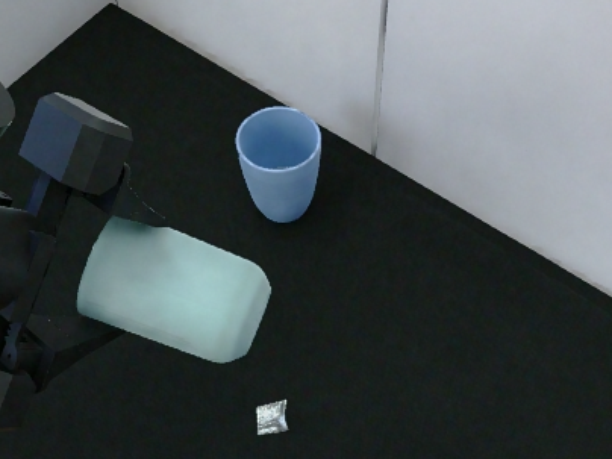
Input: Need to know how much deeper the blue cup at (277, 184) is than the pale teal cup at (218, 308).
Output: approximately 11.7 in
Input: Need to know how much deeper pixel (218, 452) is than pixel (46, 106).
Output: approximately 11.4 in
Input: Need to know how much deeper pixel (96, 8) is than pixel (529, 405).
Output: approximately 11.8 in
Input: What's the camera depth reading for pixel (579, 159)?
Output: approximately 29.6 in
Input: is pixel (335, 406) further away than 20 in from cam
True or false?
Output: true
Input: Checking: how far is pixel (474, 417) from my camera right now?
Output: approximately 30.9 in
